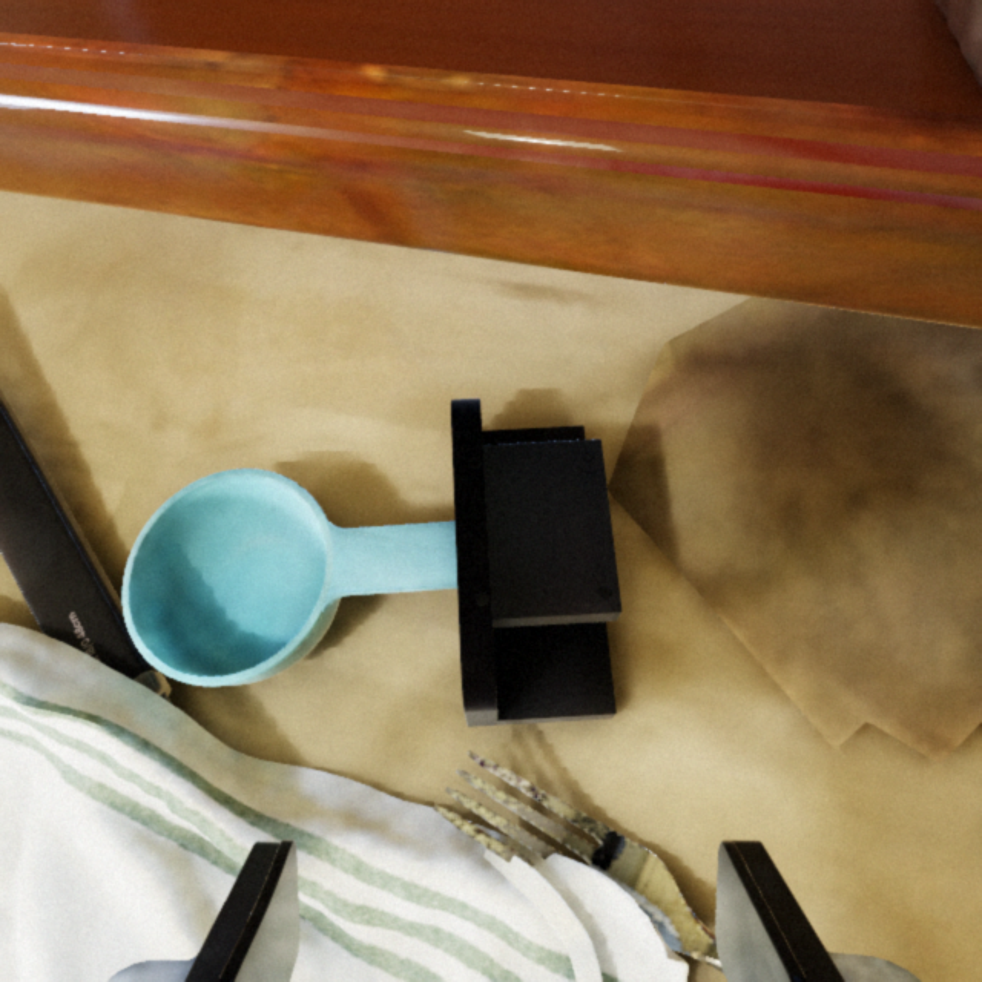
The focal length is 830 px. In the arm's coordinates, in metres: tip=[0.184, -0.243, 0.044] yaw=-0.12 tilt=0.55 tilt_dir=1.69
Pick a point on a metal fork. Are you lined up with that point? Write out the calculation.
Metal fork: pixel (628, 858)
Where the gripper would land: (550, 859)
Offset right in the picture ≈ 0.023 m
Offset up in the picture ≈ 0.001 m
Picture right, in the arm's axes = (cos(yaw), sin(yaw)) = (cos(-0.12), sin(-0.12)) = (0.993, -0.120)
Picture up, in the arm's axes = (-sin(yaw), cos(yaw)) = (0.120, 0.993)
Move = offset right · picture right + offset up · picture up = 0.023 · (0.993, -0.120) + 0.001 · (0.120, 0.993) = (0.023, -0.002) m
Goal = tip + move = (0.184, -0.243) + (0.023, -0.002) = (0.207, -0.245) m
Length of the move = √(0.023² + (-0.002)²) = 0.023 m
Lined up (within 0.02 m)? 0.023 ≥ 0.02, so no
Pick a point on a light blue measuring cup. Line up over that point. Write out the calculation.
Light blue measuring cup: pixel (214, 600)
Where the gripper would land: (550, 859)
Offset right in the picture ≈ -0.117 m
Offset up in the picture ≈ 0.084 m
Picture right, in the arm's axes = (cos(yaw), sin(yaw)) = (cos(-0.12), sin(-0.12)) = (0.993, -0.120)
Picture up, in the arm's axes = (-sin(yaw), cos(yaw)) = (0.120, 0.993)
Move = offset right · picture right + offset up · picture up = -0.117 · (0.993, -0.120) + 0.084 · (0.120, 0.993) = (-0.106, 0.097) m
Goal = tip + move = (0.184, -0.243) + (-0.106, 0.097) = (0.078, -0.146) m
Length of the move = √((-0.106)² + 0.097²) = 0.144 m
Lined up already (within 0.02 m)? 0.144 ≥ 0.02, so no
